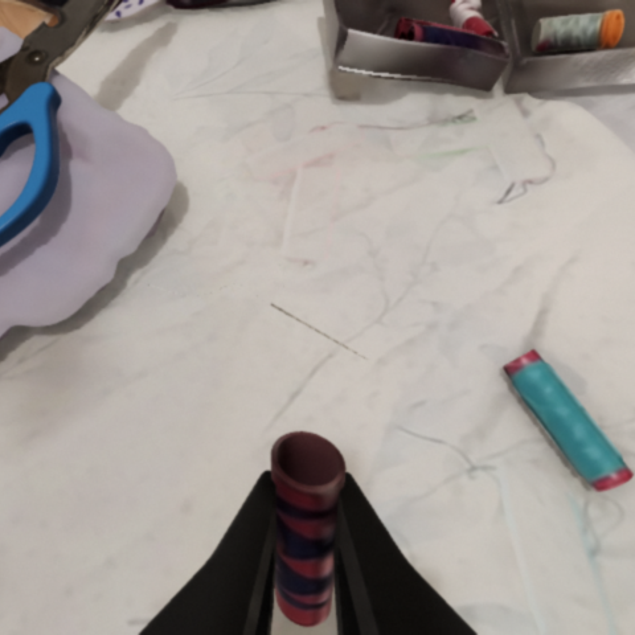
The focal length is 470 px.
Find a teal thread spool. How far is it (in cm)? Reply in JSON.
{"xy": [564, 410], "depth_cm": 18.3}
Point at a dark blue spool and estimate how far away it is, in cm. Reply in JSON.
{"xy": [484, 45], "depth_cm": 24.6}
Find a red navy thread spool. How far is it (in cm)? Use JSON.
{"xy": [310, 531], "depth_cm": 9.6}
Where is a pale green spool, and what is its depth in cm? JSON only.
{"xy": [607, 37], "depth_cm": 26.6}
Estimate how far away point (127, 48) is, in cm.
30.2
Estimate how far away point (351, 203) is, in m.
0.247
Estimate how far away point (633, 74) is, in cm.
26.7
